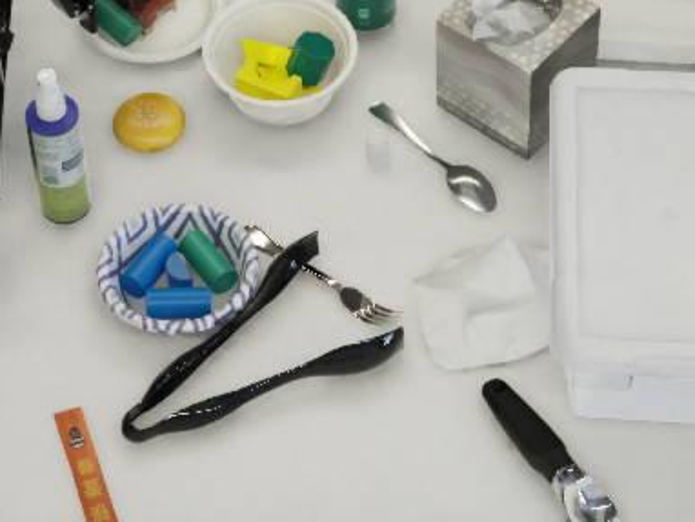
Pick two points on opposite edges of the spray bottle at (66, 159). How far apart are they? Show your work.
True size ≈ 5.0 cm
Endpoints: (33, 165), (85, 156)
Size in the image = √((85 − 33)² + (165 − 156)²) = 53 px
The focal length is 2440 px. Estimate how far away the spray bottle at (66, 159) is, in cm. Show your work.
Distance from the camera = focal length × true size ÷ size in the image = 2440 × 5.0 ÷ 53 = 230.2 cm
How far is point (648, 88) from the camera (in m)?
2.251
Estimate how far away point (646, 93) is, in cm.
225.1
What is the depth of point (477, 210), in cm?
231.7
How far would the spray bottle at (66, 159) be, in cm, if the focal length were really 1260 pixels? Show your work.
Distance from the camera = focal length × true size ÷ size in the image = 1260 × 5.0 ÷ 53 = 118.9 cm
